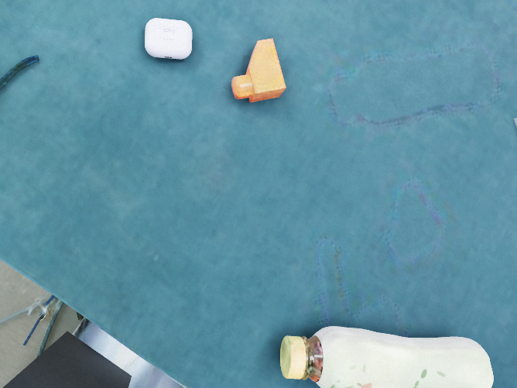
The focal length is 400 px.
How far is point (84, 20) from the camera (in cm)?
46.5
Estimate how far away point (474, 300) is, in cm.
49.1
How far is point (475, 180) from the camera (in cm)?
52.0
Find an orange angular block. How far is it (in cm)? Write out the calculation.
Pixel: (258, 75)
Edge pixels: (232, 78), (280, 65)
Span in pixels = sqrt((280 - 232)**2 + (78 - 65)**2) = 50 px
Real span ~ 5.8 cm
Depth = focal length * real span / span in pixels = 400 * 5.8 / 50 = 46.4 cm
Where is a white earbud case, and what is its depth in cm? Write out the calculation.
Pixel: (173, 46)
Edge pixels: (144, 36), (191, 40)
Span in pixels = sqrt((191 - 144)**2 + (40 - 36)**2) = 47 px
Real span ~ 5.3 cm
Depth = focal length * real span / span in pixels = 400 * 5.3 / 47 = 45.1 cm
